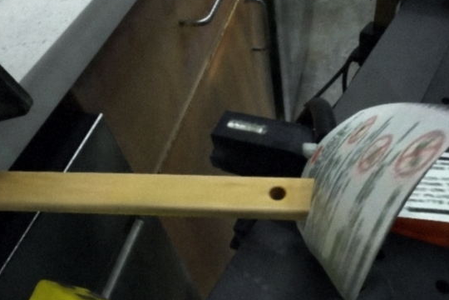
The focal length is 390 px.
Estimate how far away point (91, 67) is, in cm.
29.6
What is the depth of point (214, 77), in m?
0.554
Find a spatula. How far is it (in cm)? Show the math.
Position in the image: (69, 187)
Edge pixels: (105, 213), (106, 173)
Size in pixels = √((106 − 105)² + (213 − 173)²) = 40 px
Physical size ≈ 1.5 cm
Depth = focal length × physical size ÷ size in pixels = 390 × 1.5 ÷ 40 = 14.6 cm
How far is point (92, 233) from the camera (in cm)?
27.2
